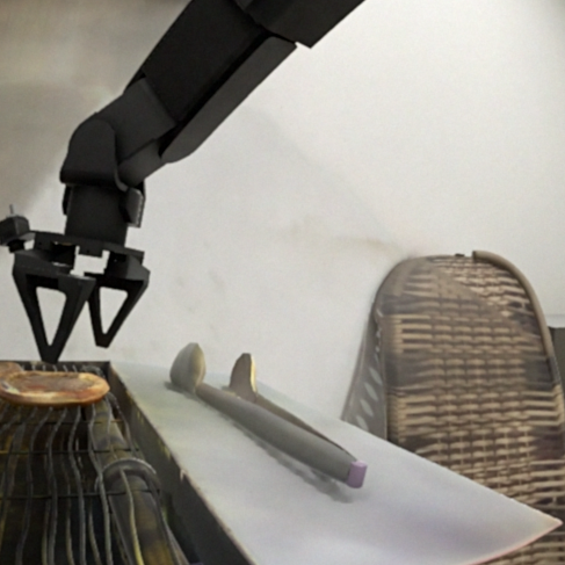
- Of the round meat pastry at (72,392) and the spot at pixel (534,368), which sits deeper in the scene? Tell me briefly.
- The spot at pixel (534,368) is further away.
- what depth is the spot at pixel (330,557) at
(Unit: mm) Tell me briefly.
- Approximately 156 mm.
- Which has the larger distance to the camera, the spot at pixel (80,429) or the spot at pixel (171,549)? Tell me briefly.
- I'd go with the spot at pixel (80,429).
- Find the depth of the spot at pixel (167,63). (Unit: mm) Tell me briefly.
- The depth is 310 mm.
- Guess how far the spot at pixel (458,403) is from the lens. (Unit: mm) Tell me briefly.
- About 772 mm from the camera.
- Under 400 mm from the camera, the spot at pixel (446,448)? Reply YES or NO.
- NO.
